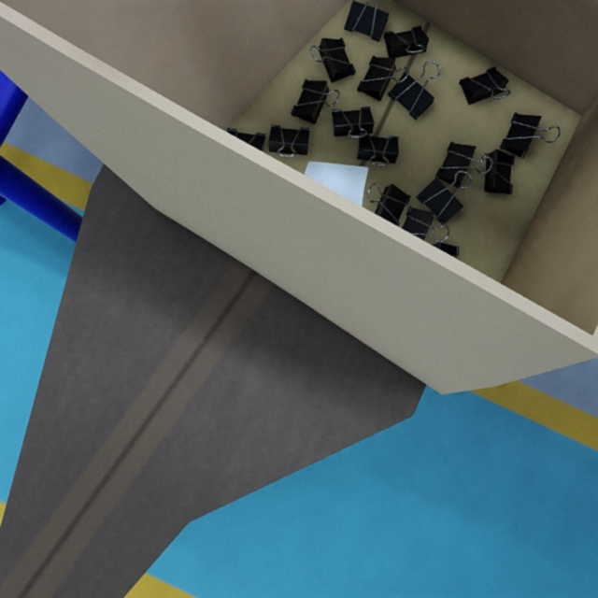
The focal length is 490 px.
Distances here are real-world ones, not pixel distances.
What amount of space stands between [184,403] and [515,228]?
1.298ft

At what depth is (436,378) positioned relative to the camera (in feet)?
1.501

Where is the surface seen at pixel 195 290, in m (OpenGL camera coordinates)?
(-0.112, 0.010, -0.537)

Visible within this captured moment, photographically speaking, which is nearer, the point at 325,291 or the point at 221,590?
the point at 325,291

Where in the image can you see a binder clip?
(448,170)

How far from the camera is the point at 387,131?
20.85 inches

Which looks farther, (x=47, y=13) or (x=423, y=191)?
(x=423, y=191)

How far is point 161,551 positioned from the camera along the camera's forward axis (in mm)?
511

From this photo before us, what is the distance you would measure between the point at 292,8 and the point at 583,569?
3.325 feet

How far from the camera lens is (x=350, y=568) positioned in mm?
886

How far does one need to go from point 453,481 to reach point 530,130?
640 mm

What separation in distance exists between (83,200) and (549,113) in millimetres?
797

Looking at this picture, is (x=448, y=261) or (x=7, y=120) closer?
(x=448, y=261)

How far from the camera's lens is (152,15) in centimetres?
38.7

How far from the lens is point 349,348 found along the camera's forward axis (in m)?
0.532

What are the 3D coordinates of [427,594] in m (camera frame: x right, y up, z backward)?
(0.229, -0.528, -0.883)

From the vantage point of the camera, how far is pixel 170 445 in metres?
0.522

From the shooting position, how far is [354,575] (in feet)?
2.904
